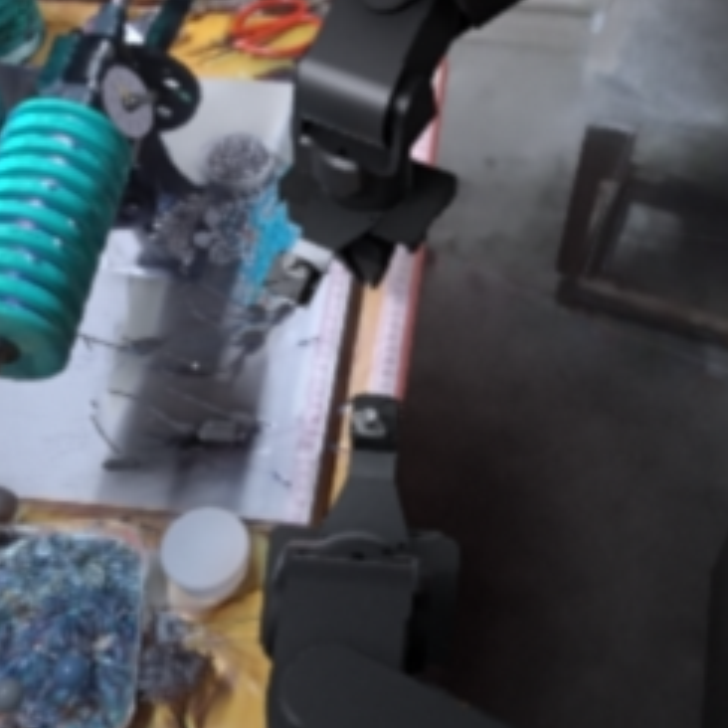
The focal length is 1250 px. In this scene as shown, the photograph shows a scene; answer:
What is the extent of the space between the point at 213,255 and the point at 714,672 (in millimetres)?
723

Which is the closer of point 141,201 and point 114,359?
point 141,201

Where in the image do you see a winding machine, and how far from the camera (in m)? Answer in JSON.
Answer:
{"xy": [25, 320], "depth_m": 0.648}

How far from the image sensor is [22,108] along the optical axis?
724 millimetres

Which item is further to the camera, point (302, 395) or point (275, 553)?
point (302, 395)

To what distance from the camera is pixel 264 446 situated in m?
0.818

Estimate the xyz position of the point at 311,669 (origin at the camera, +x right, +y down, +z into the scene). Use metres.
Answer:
(-0.021, 0.126, 0.530)

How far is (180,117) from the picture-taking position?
87.9 cm

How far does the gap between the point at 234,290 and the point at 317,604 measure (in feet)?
1.197

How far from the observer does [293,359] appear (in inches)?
33.59

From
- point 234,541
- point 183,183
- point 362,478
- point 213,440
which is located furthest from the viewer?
point 183,183

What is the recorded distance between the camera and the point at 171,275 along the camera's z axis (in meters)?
0.892

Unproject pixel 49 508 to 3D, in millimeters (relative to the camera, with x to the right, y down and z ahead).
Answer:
(-200, 91, 814)

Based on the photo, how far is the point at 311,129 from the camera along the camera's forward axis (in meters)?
0.748

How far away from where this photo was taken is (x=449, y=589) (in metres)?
0.671

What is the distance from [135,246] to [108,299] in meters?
0.046

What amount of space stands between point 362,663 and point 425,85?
336 mm

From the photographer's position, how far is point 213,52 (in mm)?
1038
